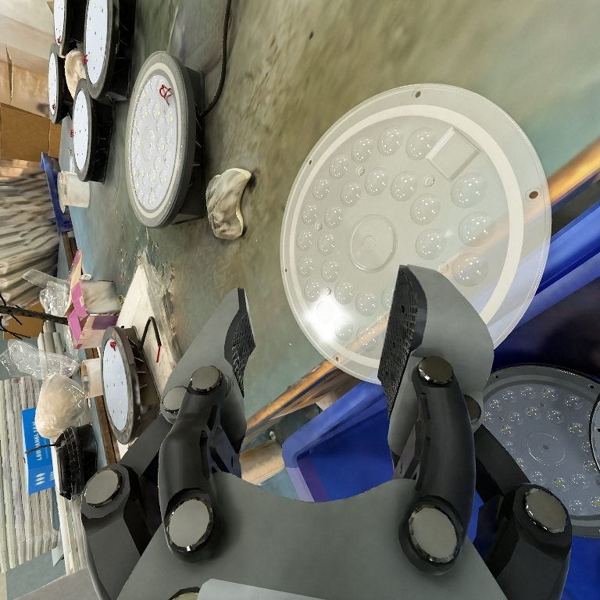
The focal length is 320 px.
(1) Which sits closer to the camera, pixel (146, 430) or pixel (63, 449), in this frame?
A: pixel (63, 449)
B: pixel (146, 430)
Solution: B
(2) Which sits closer to the camera, pixel (263, 276) or pixel (108, 136), in this frame?
A: pixel (263, 276)
B: pixel (108, 136)
Solution: A
(3) Which sits closer to the camera, pixel (495, 567) or pixel (73, 64), in this frame?
A: pixel (73, 64)
B: pixel (495, 567)
Solution: B
(4) Is pixel (505, 466) at less than 0.035 metres from the camera?
A: No
B: Yes
Solution: A
